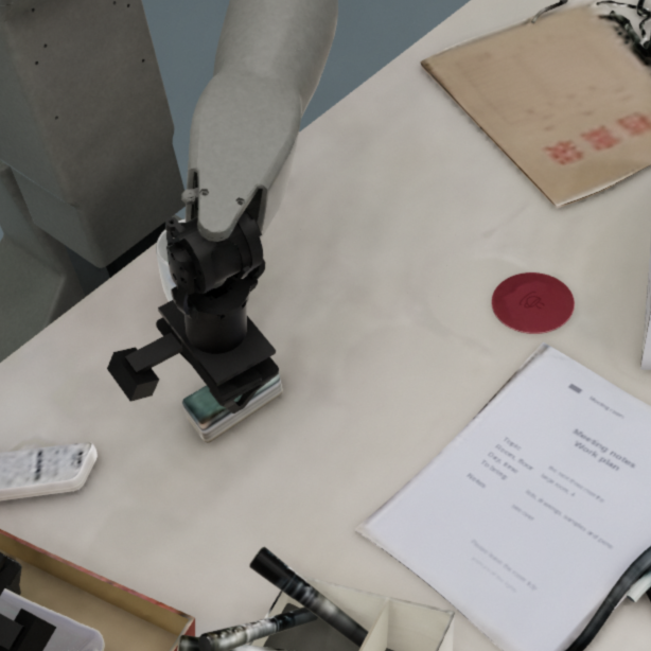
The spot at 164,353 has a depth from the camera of 94.1 centimetres.
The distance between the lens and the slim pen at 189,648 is 83.5 centimetres.
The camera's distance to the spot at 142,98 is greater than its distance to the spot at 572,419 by 25.8 centimetres.
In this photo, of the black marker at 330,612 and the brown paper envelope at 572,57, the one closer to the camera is the black marker.
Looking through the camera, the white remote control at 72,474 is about 103.7 centimetres away.
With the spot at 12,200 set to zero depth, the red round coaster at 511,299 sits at -43.9 centimetres.
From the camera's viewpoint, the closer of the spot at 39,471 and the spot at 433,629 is the spot at 433,629.
